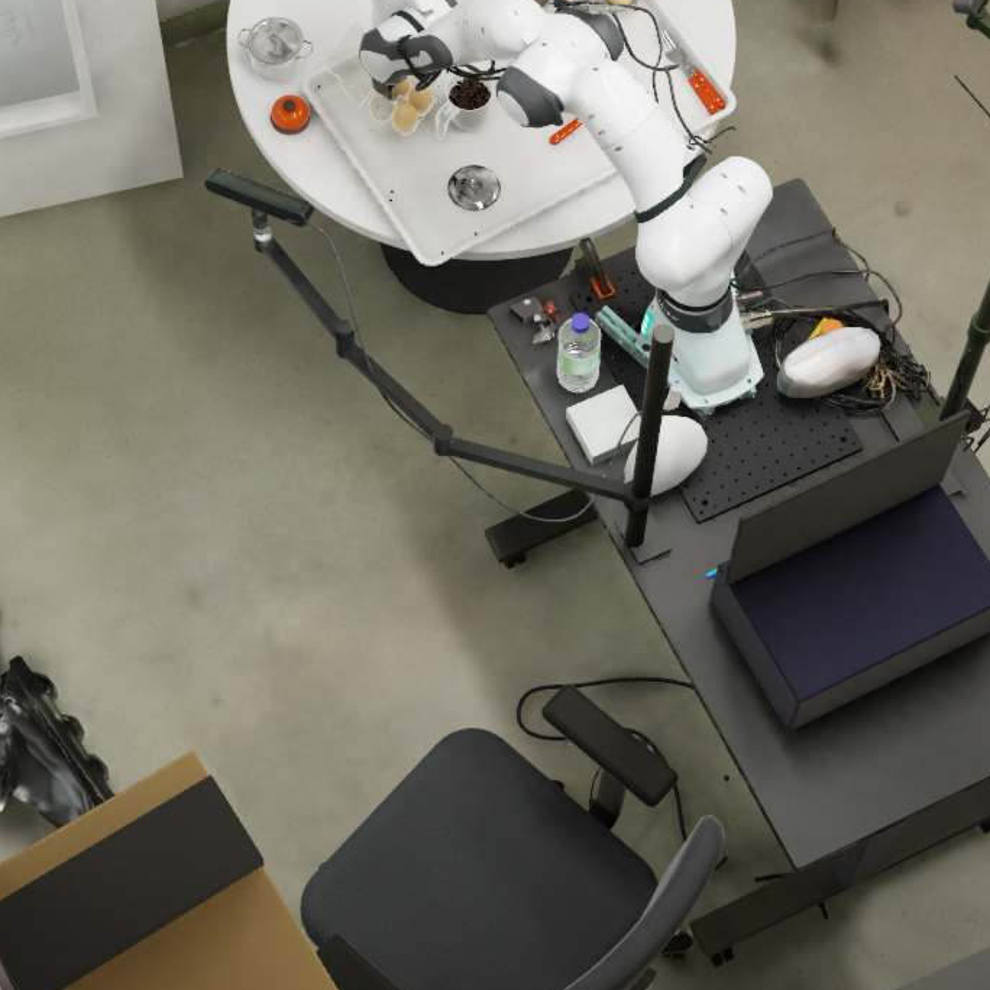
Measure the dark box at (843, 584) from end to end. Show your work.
Physical size ≈ 39.9 cm
Edge pixels: (734, 639), (965, 524)
Size in the image = √((965 - 734)² + (639 - 524)²) = 258 px
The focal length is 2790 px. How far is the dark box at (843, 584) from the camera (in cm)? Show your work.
Depth = focal length × physical size / size in the image = 2790 × 39.9 / 258 = 431.5 cm
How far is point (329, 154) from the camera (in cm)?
486.6
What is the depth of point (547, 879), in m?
4.54
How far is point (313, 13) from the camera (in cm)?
500.2
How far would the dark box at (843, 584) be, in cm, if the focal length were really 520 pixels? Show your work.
Depth = focal length × physical size / size in the image = 520 × 39.9 / 258 = 80.4 cm
